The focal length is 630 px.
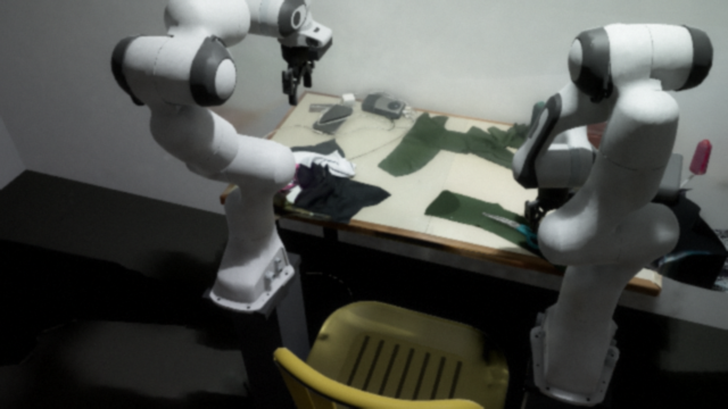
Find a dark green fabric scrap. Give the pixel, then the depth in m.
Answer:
(515, 132), 2.004 m

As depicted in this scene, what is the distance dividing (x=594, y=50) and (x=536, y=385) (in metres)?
0.70

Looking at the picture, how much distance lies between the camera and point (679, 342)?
7.534 feet

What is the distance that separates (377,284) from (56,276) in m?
1.29

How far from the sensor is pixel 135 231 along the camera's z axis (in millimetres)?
2836

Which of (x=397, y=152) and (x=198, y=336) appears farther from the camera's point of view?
(x=198, y=336)

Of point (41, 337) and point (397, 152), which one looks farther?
point (41, 337)

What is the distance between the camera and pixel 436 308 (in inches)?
96.41

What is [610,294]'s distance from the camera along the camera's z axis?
119.6 centimetres

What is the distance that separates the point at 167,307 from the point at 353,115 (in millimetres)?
1029

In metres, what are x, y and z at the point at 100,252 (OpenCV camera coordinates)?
(-1.151, 0.211, 2.736)

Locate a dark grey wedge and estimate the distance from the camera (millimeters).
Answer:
(337,109), 2150 millimeters

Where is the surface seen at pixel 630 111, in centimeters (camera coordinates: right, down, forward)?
(41.0, -14.2, 96.1)

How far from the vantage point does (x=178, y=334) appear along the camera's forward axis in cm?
238.7

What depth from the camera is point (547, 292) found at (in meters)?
2.50

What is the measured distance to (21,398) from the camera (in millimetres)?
2194

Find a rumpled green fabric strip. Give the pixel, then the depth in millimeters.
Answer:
[454, 141], 2002 millimeters

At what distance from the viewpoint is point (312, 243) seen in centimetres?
274.3

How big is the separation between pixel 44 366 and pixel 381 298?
1.27 m

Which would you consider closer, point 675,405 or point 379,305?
point 379,305
